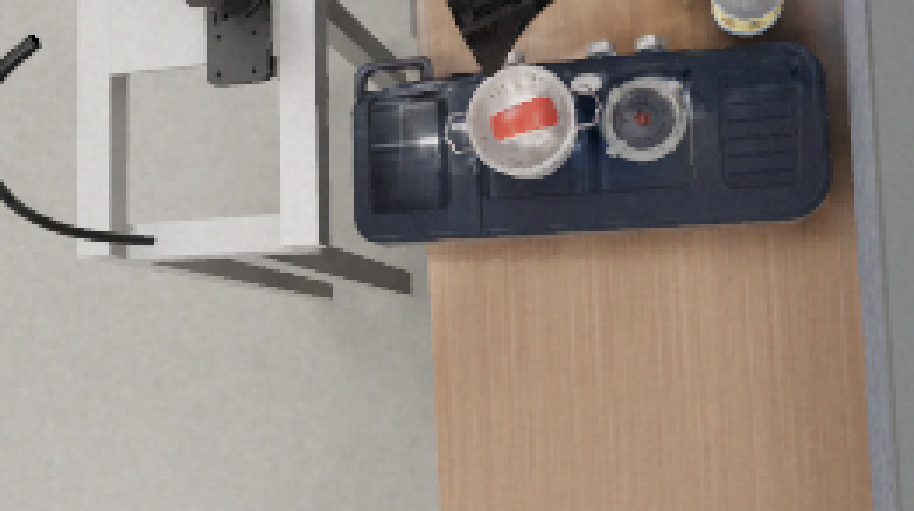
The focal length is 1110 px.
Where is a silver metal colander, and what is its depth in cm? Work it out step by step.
Position in the image: (544, 148)
Opposite edges: (485, 160), (557, 77)
Span in the image = √((557 − 485)² + (160 − 77)²) = 110 px
True span ≈ 9.8 cm
Depth = focal length × true span / span in the image = 1110 × 9.8 / 110 = 98.9 cm
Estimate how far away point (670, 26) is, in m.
1.051
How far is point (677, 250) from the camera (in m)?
1.032
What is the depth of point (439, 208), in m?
1.083
